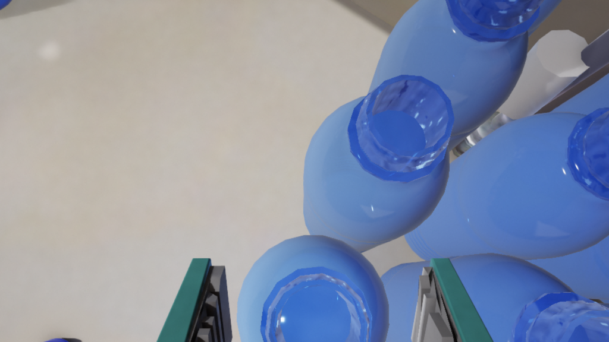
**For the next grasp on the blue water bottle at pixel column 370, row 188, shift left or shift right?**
right

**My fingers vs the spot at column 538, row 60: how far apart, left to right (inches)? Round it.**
right: 4 in

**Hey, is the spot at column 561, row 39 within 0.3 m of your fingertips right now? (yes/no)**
yes

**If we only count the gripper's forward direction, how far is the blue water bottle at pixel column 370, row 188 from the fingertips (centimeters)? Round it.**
about 5 cm

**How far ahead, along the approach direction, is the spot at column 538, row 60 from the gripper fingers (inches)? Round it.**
about 4 in

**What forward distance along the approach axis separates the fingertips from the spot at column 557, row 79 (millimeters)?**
about 103 mm

